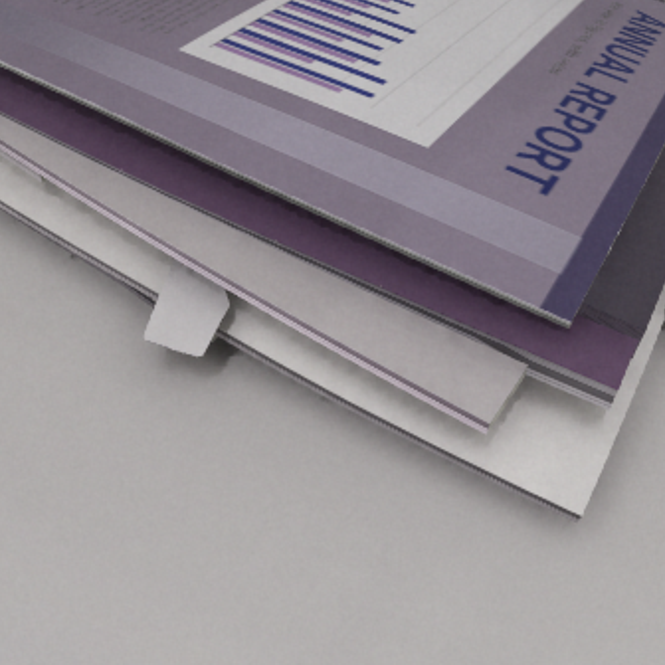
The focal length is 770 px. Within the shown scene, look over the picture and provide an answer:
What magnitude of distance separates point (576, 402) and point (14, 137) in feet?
0.525

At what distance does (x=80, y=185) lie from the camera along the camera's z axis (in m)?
0.183

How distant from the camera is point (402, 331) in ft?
0.508

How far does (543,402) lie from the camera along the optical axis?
6.40 inches

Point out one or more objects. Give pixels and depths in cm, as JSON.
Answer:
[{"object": "purple magazine", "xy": [578, 84], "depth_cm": 20.6}]

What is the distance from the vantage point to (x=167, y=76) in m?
0.198

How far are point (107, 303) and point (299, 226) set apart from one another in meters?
0.054

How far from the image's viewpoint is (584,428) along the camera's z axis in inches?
6.23

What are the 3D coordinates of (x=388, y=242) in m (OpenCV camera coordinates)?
(0.012, -0.019, 0.160)

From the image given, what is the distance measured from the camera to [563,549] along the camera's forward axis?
0.477ft

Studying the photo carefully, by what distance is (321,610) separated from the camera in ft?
0.455

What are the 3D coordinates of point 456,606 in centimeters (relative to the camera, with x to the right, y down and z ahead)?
(2.2, 5.2, 13.9)

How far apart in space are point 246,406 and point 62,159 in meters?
0.082

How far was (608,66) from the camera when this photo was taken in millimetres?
215
